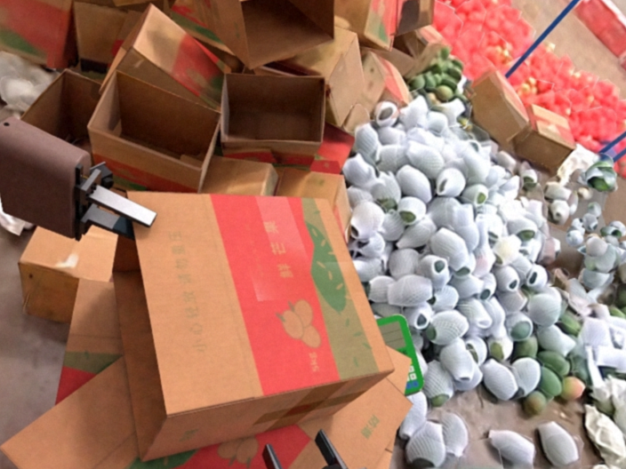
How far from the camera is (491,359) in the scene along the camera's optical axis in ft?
6.298

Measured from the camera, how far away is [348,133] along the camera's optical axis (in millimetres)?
1927

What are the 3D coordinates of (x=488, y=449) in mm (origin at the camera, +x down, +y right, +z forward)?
(744, 611, 1579)

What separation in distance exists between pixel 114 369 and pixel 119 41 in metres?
1.437

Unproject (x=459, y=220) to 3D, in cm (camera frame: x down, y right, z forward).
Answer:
(-4.9, 57.1, 185.0)

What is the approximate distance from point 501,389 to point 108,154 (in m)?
1.626

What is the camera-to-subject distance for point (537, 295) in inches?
81.61

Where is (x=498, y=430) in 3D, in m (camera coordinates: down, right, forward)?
(0.758, 0.719, 1.766)

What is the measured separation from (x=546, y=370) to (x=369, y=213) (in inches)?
41.46

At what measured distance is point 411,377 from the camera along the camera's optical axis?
1.340m

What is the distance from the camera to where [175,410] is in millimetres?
495

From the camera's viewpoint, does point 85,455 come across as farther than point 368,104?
No

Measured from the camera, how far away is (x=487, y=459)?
148.9 centimetres

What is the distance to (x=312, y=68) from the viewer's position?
5.051 ft

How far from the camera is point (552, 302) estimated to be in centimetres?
204.8

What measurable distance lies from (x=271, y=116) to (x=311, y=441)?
50.18 inches

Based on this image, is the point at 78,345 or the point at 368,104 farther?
the point at 368,104

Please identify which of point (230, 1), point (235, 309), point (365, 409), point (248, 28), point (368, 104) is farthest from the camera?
point (368, 104)

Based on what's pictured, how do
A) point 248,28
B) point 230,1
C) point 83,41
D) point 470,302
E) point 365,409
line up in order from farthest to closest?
point 470,302
point 83,41
point 248,28
point 230,1
point 365,409

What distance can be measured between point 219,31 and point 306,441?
3.879ft

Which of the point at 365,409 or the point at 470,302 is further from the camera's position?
the point at 470,302

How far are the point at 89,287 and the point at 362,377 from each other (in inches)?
18.17

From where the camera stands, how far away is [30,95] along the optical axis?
1.726m
